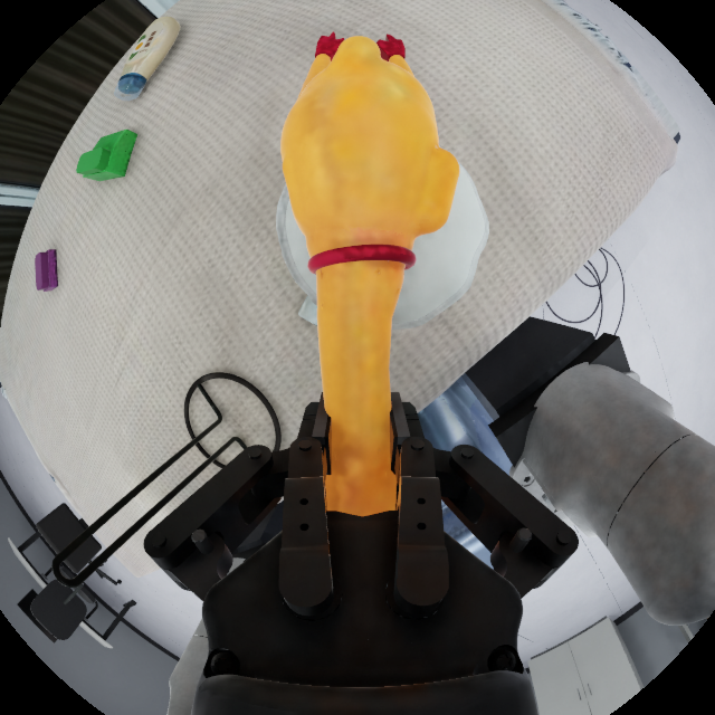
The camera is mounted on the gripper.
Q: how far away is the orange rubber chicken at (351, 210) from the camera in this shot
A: 3.9 inches.
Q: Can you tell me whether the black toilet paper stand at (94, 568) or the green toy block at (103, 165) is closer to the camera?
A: The black toilet paper stand.
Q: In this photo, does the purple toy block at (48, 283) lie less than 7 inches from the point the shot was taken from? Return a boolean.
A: False
